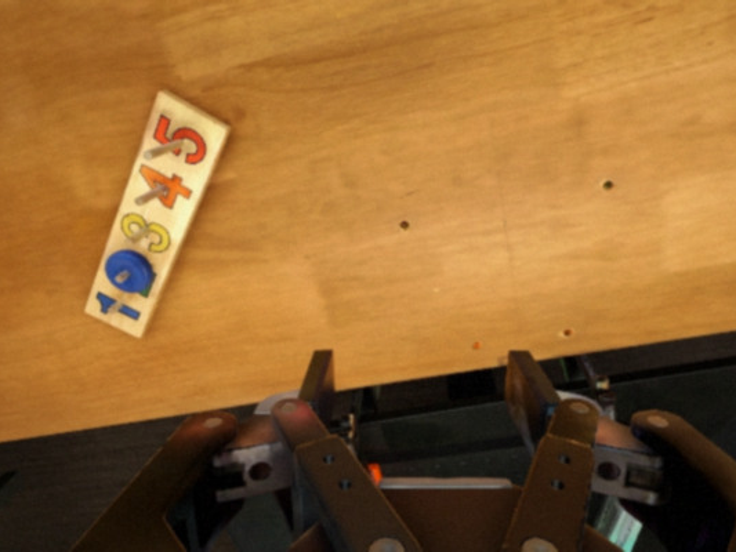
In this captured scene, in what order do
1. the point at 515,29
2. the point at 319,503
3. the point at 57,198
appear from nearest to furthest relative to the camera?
the point at 319,503 < the point at 515,29 < the point at 57,198

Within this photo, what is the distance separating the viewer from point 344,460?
0.104 metres

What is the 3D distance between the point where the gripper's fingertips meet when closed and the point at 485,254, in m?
0.235

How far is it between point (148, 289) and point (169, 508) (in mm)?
364

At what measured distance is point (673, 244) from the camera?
1.238 feet

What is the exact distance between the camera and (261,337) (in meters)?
0.454

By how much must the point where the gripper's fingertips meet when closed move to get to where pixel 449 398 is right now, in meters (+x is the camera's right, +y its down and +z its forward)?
(0.113, 0.164, 0.598)

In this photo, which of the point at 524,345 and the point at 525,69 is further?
the point at 524,345

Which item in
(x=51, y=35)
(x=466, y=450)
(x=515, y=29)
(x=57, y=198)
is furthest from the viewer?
(x=466, y=450)

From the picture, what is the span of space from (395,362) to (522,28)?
0.291m

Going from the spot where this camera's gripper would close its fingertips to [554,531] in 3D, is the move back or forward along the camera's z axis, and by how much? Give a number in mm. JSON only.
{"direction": "back", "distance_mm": 98}

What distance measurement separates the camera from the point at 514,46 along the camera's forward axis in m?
0.330

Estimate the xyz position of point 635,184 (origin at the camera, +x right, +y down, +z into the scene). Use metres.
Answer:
(0.204, -0.070, 0.360)

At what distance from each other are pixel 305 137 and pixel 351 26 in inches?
3.30

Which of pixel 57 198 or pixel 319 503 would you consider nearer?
pixel 319 503

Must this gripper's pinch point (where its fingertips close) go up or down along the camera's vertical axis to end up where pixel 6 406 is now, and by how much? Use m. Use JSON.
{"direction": "down", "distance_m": 0.103}

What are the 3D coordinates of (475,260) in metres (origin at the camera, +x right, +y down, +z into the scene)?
(0.090, -0.013, 0.400)

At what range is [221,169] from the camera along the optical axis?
38.9 centimetres

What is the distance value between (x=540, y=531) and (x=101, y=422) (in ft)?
1.796

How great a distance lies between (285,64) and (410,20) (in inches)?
3.70

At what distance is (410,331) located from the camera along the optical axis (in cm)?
43.6

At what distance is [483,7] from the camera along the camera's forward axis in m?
0.322

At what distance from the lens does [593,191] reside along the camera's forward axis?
0.366 meters

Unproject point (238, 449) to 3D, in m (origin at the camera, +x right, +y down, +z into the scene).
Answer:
(-0.033, 0.044, 0.124)

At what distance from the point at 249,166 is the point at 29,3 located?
0.603 feet

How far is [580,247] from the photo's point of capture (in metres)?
0.386
